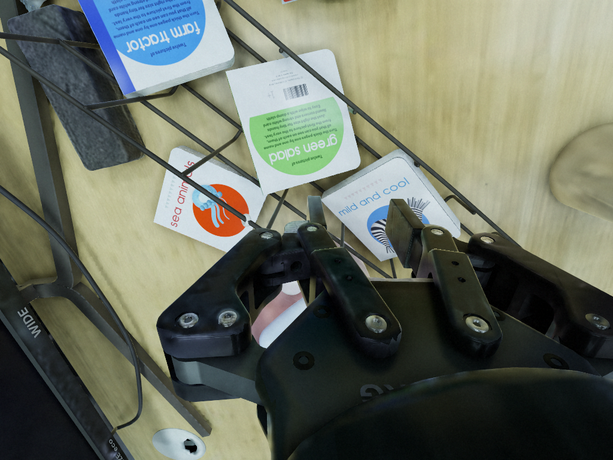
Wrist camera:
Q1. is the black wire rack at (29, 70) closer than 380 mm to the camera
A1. Yes

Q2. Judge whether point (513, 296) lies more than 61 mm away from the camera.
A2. Yes

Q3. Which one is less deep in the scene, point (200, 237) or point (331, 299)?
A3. Point (331, 299)

